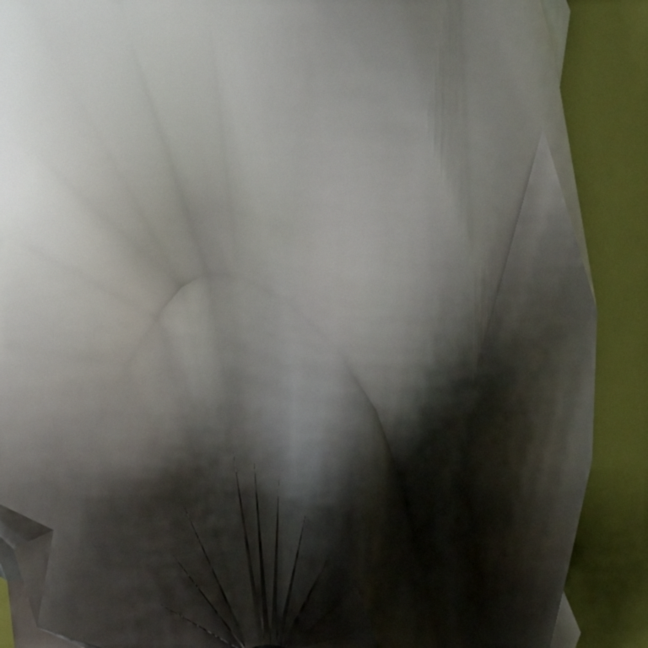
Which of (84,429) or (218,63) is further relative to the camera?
(84,429)

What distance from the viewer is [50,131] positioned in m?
0.068

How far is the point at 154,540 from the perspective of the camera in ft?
0.285

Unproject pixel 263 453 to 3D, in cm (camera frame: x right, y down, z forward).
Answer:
(-0.7, 1.5, 8.3)

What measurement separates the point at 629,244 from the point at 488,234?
0.209 feet

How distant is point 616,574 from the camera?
163 millimetres

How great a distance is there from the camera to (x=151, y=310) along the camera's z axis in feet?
0.277

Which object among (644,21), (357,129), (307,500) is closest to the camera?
(357,129)

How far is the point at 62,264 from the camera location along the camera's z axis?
78 mm

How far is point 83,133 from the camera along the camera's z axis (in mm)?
69

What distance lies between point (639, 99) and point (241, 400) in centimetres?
7.5

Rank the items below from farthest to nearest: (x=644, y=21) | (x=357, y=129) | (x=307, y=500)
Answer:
(x=644, y=21)
(x=307, y=500)
(x=357, y=129)

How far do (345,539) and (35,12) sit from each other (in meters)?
0.061

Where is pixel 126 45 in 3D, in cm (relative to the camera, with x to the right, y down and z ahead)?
(-1.7, -2.4, 6.3)

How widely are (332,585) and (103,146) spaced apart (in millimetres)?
54

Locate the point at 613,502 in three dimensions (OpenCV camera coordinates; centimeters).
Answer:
(6.0, 3.7, 15.1)

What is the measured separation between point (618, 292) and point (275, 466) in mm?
74

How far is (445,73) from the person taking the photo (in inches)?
2.38

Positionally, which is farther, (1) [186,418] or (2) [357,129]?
(1) [186,418]

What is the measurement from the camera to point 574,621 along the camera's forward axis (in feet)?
0.369

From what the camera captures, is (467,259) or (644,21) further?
(644,21)

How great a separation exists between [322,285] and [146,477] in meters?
0.034

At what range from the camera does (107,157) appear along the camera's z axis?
0.071m
